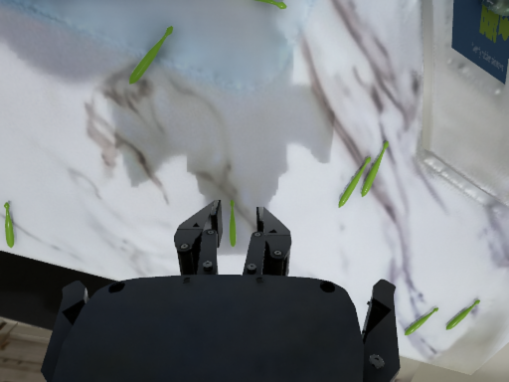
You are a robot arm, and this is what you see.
tip-to-green soft lure at (233, 240) offset (mm; count right and down and forward as positive) = (-7, 31, 20)
tip-to-spot at pixel (158, 49) offset (mm; positive means right and down and forward) = (-49, -111, 21)
tip-to-spot at pixel (96, 277) offset (mm; count right and down and forward as positive) = (-278, 237, 200)
tip-to-spot at pixel (481, 31) offset (mm; count right and down and forward as positive) = (140, -119, 7)
